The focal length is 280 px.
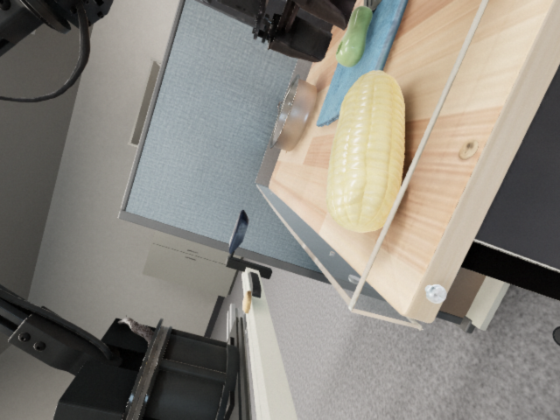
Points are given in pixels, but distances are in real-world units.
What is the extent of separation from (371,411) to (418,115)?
0.96 meters

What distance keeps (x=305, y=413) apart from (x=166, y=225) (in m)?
1.06

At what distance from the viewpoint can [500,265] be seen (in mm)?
127

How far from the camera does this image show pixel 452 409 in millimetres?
630

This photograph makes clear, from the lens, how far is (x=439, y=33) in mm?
146

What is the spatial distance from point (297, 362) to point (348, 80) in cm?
140.5

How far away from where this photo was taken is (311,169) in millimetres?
278

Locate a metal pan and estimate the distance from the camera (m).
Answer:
[299,103], 0.337 m

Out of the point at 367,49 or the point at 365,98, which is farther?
the point at 367,49

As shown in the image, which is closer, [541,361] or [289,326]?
[541,361]

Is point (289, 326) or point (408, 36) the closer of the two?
point (408, 36)

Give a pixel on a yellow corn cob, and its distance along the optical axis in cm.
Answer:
(354, 145), 12.4 cm

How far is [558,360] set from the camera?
501 millimetres

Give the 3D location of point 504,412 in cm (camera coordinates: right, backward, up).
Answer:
(40.5, -54.5, -36.8)

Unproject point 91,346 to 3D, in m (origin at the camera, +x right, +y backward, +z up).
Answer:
(-0.171, -0.244, -0.124)

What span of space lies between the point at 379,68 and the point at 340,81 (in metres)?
0.07

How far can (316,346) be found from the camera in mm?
1247

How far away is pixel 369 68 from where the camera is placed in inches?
7.79

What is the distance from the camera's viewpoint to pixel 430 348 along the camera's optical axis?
726 millimetres
